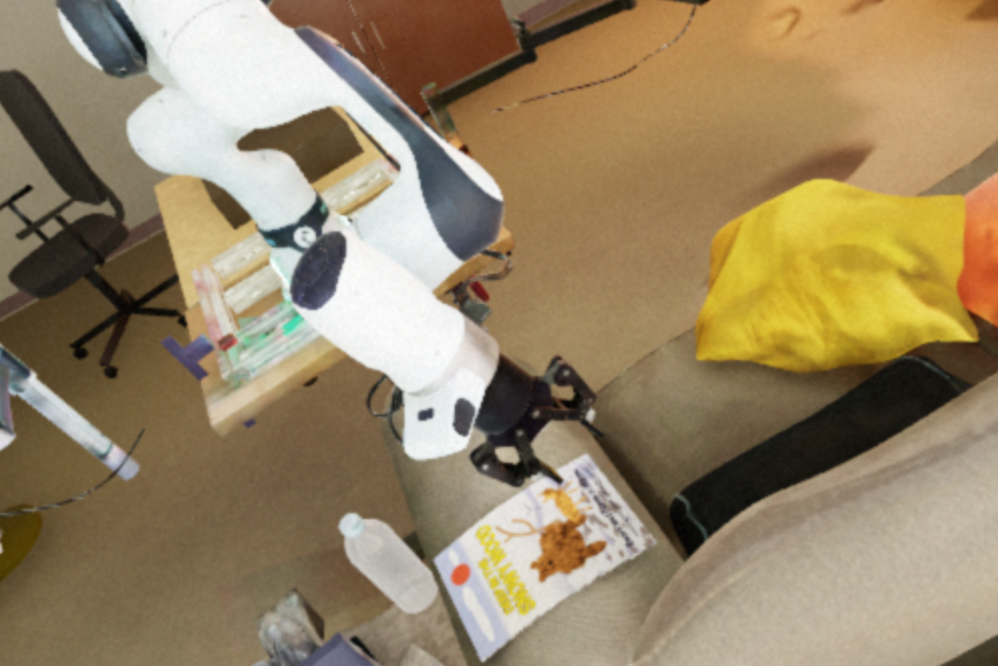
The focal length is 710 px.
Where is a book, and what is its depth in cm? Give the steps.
Position in the image: (479, 574)
Edge pixels: (456, 607), (619, 496)
Apparent span = √((619 - 456)² + (607 - 496)²) = 197 px
Real span ≈ 22.5 cm
Depth = focal length × real span / apparent span = 710 × 22.5 / 197 = 81.1 cm
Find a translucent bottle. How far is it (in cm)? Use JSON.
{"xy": [383, 552], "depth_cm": 90.4}
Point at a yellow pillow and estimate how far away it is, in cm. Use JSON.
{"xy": [852, 274], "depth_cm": 109.0}
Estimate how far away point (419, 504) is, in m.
0.973
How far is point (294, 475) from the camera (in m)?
2.265
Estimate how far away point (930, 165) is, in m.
2.218
